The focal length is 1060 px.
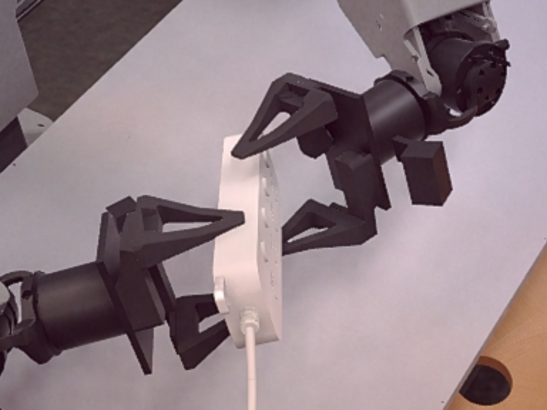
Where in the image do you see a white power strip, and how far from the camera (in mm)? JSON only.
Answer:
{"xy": [248, 295], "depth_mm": 690}

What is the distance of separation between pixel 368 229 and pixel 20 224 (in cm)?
37.4

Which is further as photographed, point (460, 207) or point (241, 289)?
point (460, 207)

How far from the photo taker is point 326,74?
3.731 ft

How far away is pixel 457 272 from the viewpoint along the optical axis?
0.96 metres

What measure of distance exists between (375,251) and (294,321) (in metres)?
0.11

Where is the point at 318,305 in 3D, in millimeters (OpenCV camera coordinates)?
(40, 89, 945)

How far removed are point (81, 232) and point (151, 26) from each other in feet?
4.10

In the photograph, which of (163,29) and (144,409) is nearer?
(144,409)

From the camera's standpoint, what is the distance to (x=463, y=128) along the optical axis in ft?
3.53

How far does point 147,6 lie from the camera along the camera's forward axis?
88.10 inches

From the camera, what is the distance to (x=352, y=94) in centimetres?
79.1

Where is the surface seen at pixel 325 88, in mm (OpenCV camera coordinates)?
(40, -89, 812)

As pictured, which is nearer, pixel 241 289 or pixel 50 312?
pixel 241 289

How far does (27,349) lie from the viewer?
2.401ft

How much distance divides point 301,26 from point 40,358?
1.904ft

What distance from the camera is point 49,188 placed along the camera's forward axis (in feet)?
3.45

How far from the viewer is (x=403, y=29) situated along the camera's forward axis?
33.39 inches
